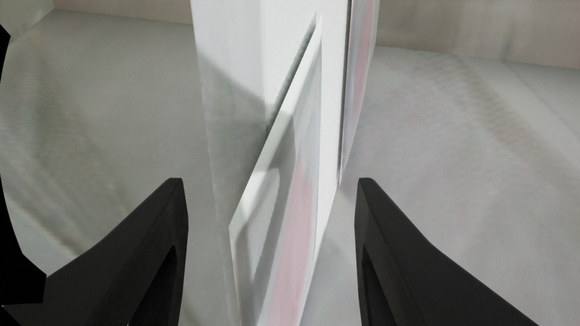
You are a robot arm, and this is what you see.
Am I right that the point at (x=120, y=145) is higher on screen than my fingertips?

Yes.

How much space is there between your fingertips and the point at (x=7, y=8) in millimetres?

360 millimeters.

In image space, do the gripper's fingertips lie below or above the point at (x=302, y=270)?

Above.

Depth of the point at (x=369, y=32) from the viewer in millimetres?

295 millimeters.

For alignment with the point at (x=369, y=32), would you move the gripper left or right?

Right.

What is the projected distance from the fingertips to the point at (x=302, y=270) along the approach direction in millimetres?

27 millimeters.

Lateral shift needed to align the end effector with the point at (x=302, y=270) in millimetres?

8 millimeters to the right.

